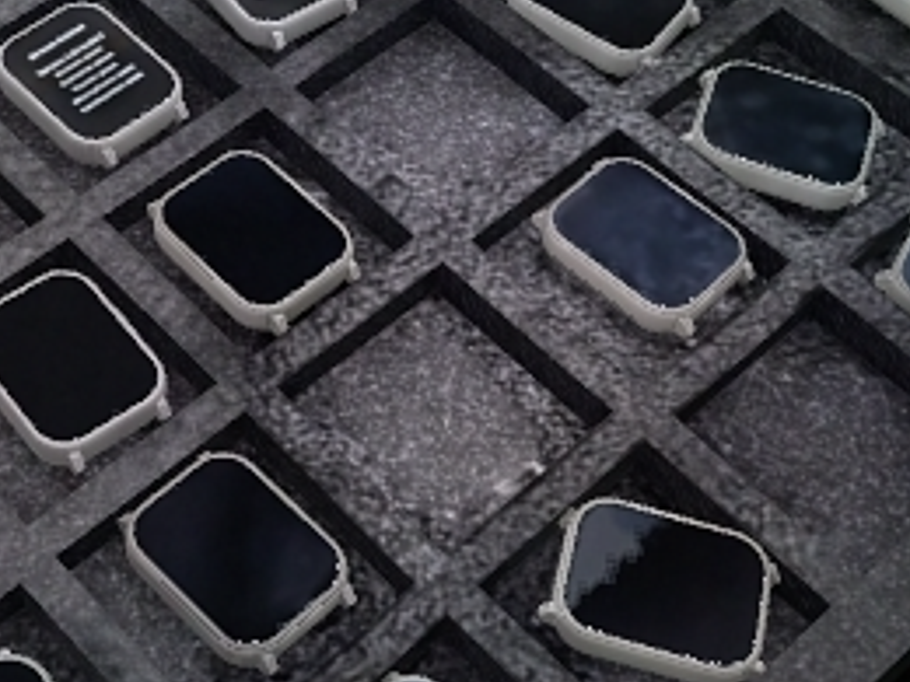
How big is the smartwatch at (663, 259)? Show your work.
Actual size ≈ 4.8 cm
Opposite edges: (570, 188), (716, 300)
Size in pixels = √((716 - 570)² + (300 - 188)²) = 184 px
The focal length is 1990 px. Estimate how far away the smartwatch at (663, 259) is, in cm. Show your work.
Distance = focal length · actual size / size in pixels = 1990 · 4.8 / 184 = 51.9 cm
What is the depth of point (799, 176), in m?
0.533
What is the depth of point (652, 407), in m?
0.487
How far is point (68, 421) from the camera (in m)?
0.480
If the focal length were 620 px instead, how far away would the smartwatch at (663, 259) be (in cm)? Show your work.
Distance = focal length · actual size / size in pixels = 620 · 4.8 / 184 = 16.2 cm
